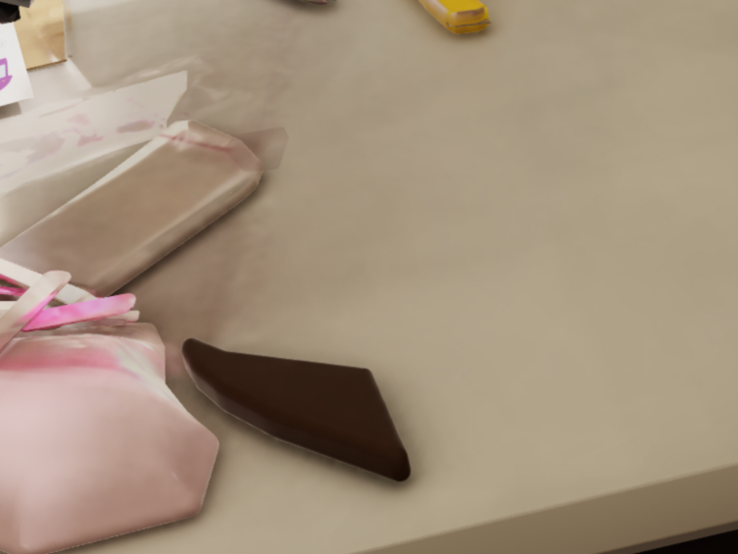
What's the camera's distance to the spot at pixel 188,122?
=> about 1065 mm
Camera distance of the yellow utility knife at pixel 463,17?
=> about 1094 mm
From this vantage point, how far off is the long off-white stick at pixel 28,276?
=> about 965 mm
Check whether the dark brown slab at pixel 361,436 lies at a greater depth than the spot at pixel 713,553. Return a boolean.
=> false
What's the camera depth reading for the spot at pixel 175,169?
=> about 1030 mm
